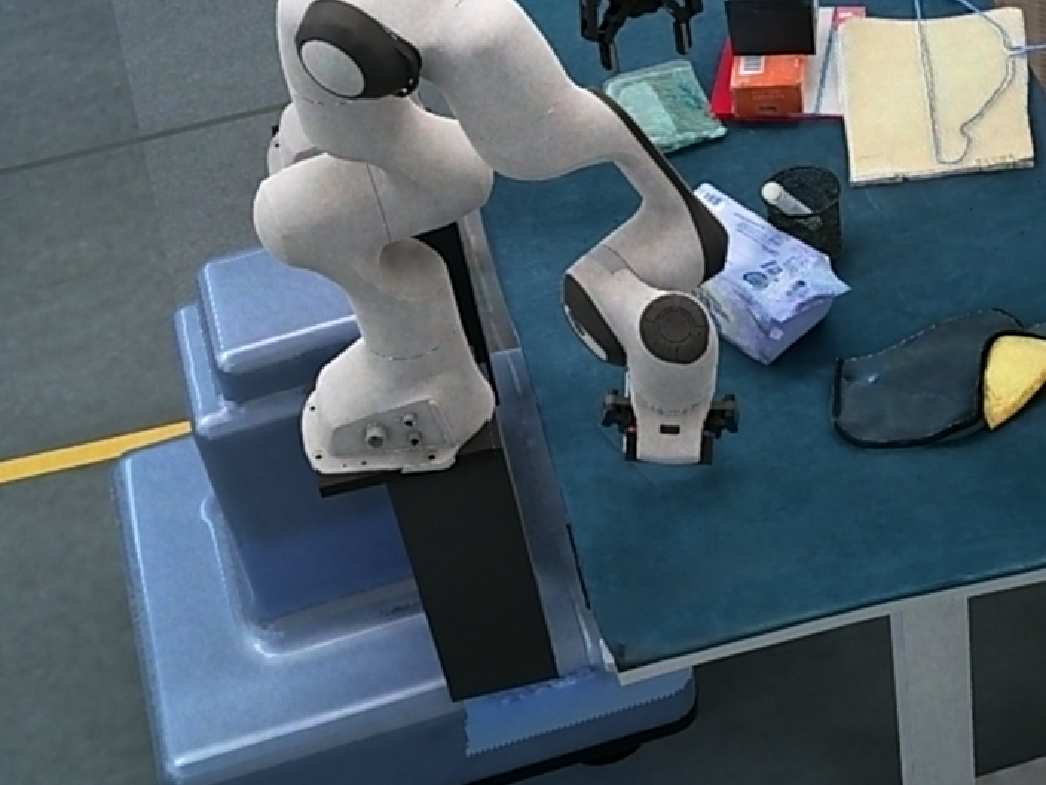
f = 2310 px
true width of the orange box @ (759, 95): 0.09 m
